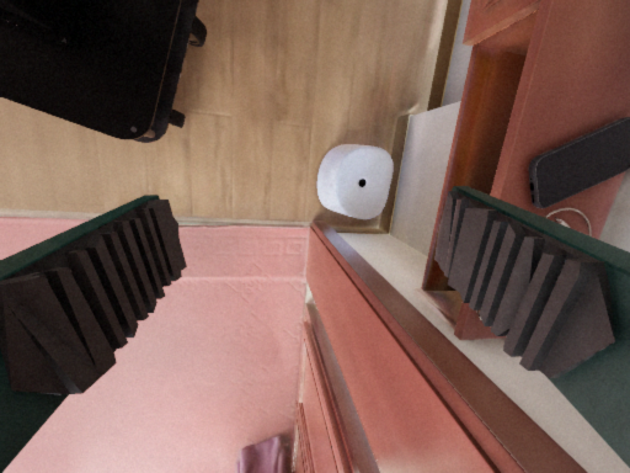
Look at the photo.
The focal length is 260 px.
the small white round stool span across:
29.0 centimetres.
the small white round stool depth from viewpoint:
90.6 centimetres.
